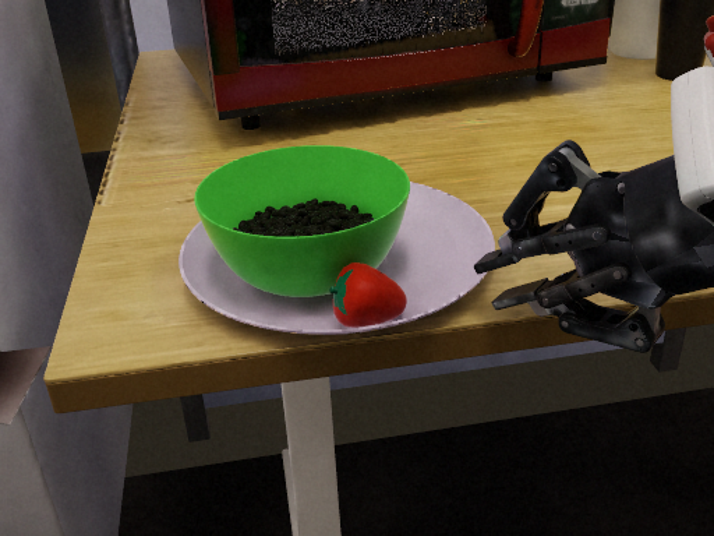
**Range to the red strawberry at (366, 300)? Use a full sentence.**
The depth of the red strawberry at (366, 300) is 50 centimeters.

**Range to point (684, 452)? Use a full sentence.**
The depth of point (684, 452) is 152 centimeters.

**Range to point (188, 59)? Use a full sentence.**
The depth of point (188, 59) is 95 centimeters.

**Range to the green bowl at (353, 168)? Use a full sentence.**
The depth of the green bowl at (353, 168) is 63 centimeters.

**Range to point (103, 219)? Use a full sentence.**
The depth of point (103, 219) is 70 centimeters.

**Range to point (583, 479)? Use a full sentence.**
The depth of point (583, 479) is 147 centimeters.

